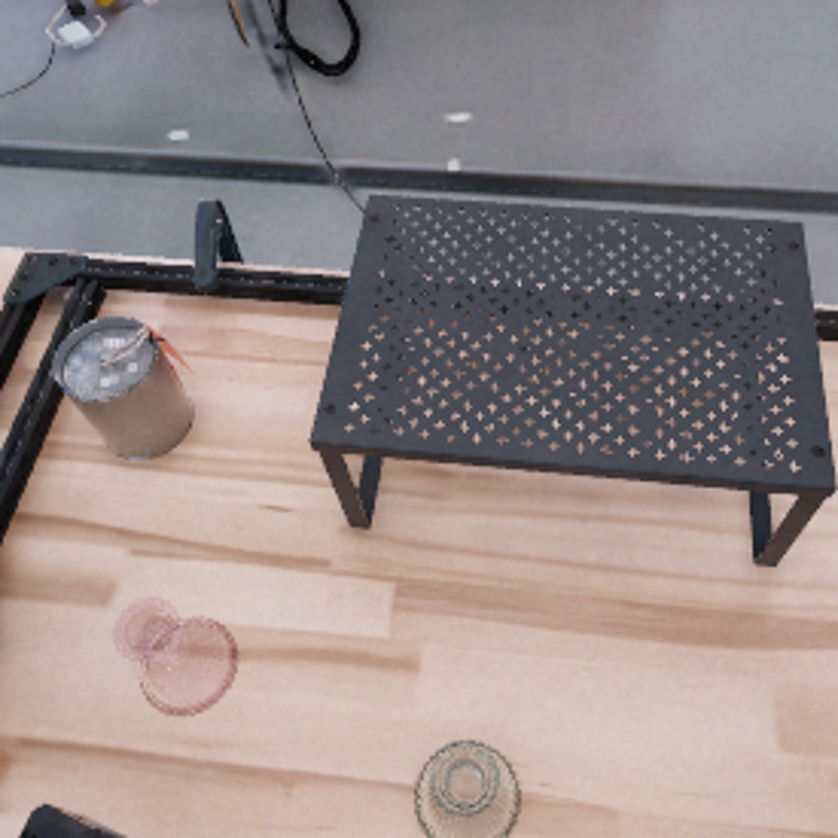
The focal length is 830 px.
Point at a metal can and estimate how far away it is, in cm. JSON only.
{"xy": [144, 437], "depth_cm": 64.4}
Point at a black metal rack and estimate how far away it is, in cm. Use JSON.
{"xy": [796, 306], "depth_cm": 56.1}
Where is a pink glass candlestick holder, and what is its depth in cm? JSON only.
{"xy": [196, 681], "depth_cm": 54.5}
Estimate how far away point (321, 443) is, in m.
0.515
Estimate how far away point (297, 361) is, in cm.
71.8
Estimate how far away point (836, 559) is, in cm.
61.1
